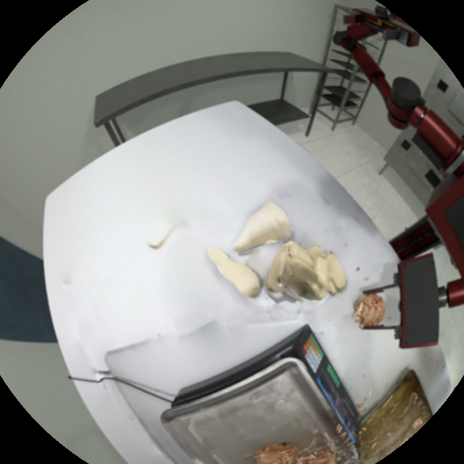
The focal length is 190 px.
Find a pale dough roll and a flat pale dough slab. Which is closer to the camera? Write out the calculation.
Pale dough roll: pixel (225, 267), depth ≈ 37.1 cm
Flat pale dough slab: pixel (265, 223), depth ≈ 41.7 cm
Depths: 37.1 < 41.7
Closer: pale dough roll
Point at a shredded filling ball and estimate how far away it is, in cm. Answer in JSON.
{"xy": [367, 313], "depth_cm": 27.1}
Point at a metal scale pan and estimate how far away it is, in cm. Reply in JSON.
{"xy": [283, 391], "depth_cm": 20.0}
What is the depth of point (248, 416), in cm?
18.3
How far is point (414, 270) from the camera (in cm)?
21.2
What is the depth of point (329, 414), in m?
0.16
